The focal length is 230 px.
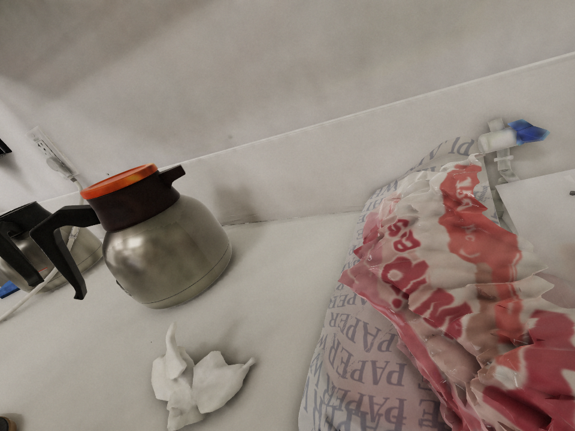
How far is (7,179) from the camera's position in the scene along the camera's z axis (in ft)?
2.48

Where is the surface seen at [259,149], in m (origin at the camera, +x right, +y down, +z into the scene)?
(-0.043, -0.109, 0.385)

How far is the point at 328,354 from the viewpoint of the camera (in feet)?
0.57

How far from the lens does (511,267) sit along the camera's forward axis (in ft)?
0.39

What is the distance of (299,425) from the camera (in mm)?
156

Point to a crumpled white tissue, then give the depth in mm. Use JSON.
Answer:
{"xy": [214, 384], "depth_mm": 208}

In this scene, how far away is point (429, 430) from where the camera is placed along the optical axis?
0.364 ft

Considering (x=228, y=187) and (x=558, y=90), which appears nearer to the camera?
(x=558, y=90)

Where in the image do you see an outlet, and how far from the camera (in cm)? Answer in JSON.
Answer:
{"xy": [42, 146], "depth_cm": 59.1}

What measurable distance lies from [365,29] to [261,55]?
13.9 centimetres

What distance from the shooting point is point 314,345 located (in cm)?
22.0

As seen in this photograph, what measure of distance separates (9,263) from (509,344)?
0.71 metres

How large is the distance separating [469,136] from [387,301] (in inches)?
10.73

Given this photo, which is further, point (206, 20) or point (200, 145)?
point (200, 145)

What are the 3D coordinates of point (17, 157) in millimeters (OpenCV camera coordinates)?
(-715, -156, 668)

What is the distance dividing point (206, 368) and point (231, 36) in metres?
0.40

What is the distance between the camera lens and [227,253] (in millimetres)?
383

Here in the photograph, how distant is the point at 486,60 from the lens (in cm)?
24.3

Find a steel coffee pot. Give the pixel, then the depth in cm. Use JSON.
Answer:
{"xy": [152, 244], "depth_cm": 30.2}

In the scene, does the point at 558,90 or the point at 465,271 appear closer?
the point at 465,271
